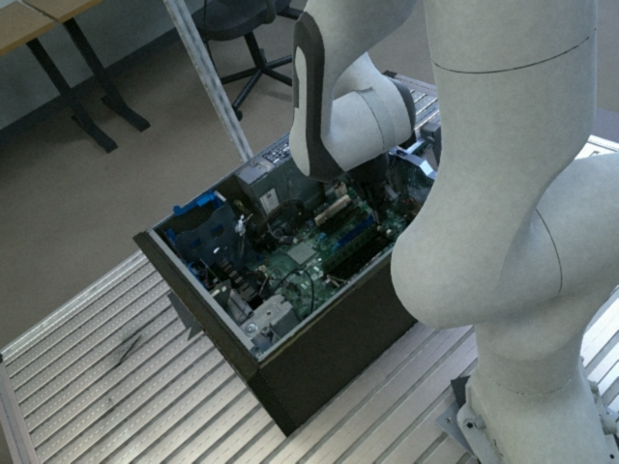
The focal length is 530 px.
How far would I have to move to get from the spot at (165, 208) to the ram stick at (330, 261) in a straight line? Round it.
=> 66 inches
Please compute the straight-line distance between the spot at (463, 125) and the spot at (21, 289). Round it.
=> 95 inches
What depth does the camera see the ram stick at (330, 261) at? Round it.
=> 38 inches
Given the spot at (139, 347) and the spot at (235, 299), return the one closer to the camera.
=> The spot at (235, 299)
How far apart are the spot at (139, 347) and the spot at (235, 299) in real space, point to point? Round it.
=> 11 inches
